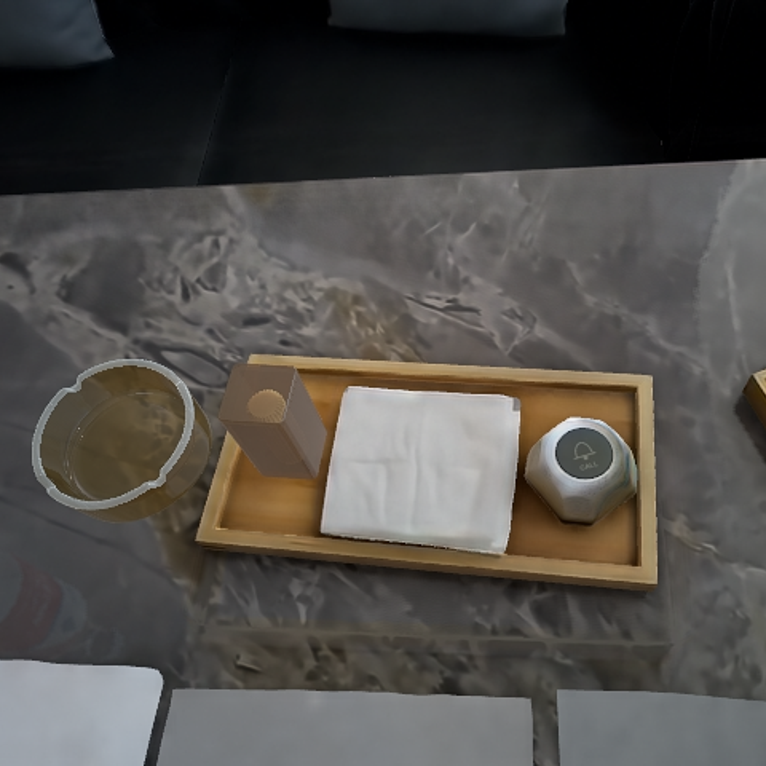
Q: the folded napkin at pixel (406, 485) how wide
A: ~117 mm
Q: So how far is the folded napkin at pixel (406, 485) from the glass ashtray at pixel (120, 460)?
A: ~199 mm
